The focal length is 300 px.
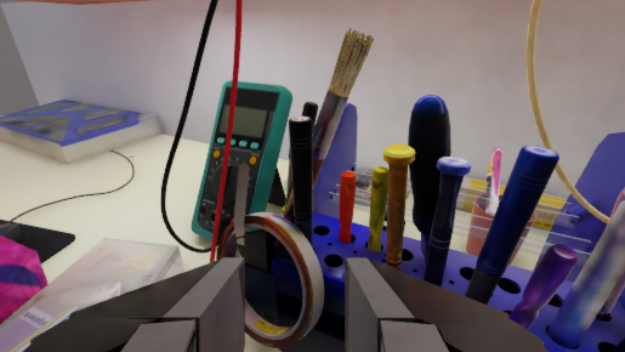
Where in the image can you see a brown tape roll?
(277, 227)

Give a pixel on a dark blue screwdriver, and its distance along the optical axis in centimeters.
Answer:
(452,183), 14.8 centimeters

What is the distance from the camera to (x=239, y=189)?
20.2 centimetres

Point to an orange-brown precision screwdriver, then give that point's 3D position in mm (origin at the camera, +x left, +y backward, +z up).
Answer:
(397, 187), at (-40, -143, -6)

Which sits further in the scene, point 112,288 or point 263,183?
point 263,183

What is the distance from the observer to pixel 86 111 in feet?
2.358

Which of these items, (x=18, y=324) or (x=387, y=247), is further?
(x=18, y=324)

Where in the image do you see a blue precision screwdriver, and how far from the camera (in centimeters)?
(532, 182), 12.3 centimeters

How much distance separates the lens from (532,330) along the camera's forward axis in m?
0.155

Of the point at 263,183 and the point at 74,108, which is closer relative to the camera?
the point at 263,183

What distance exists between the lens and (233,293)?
2.77 inches

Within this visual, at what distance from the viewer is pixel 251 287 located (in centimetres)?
21.9

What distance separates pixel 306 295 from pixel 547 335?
0.124 metres

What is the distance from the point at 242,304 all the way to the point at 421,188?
0.412 feet

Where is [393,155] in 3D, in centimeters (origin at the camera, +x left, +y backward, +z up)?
(-3.6, -13.4, 0.9)

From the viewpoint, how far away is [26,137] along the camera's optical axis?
1.886ft

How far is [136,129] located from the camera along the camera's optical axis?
0.644 metres

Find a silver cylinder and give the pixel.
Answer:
[607, 261]

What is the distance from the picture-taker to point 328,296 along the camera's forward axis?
188 mm

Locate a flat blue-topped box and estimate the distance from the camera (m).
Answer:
[43,124], 0.613 m

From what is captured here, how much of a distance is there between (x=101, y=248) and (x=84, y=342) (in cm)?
30.5

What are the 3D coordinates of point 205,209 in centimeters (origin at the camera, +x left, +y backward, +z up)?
(12.3, -33.9, -3.9)

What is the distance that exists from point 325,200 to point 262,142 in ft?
0.325
